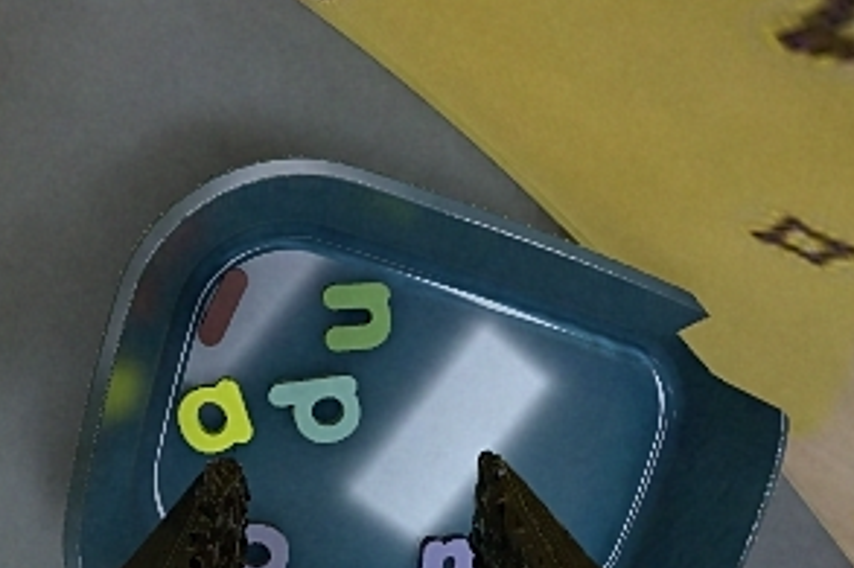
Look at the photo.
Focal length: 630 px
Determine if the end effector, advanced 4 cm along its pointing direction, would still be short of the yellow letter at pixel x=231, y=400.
yep
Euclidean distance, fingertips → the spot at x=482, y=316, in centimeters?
14.7 cm.
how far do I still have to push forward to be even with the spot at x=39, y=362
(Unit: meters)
Approximately 0.093 m.
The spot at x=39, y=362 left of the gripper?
yep
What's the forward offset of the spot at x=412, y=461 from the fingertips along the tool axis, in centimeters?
The spot at x=412, y=461: 9.4 cm.
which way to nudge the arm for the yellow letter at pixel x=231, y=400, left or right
The answer is left.
